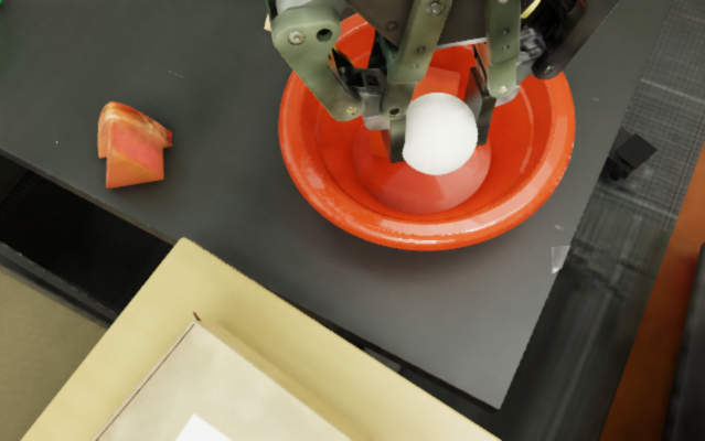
### From this vantage point, how far off is the red block near (x=131, y=137)?
around 0.39 m

### What is the distance between the camera and the spot at pixel (x=328, y=279)?
around 0.37 m

### From the camera, how far is the spot at pixel (x=410, y=356)?
around 0.35 m

### Is the white ball near (x=429, y=132) more distant from the camera than 0.1 m? Return a boolean.
true

### Quick one: depth of the spot at pixel (x=328, y=97)?
around 0.24 m

### What's the depth to the spot at pixel (x=353, y=384)?
around 0.32 m

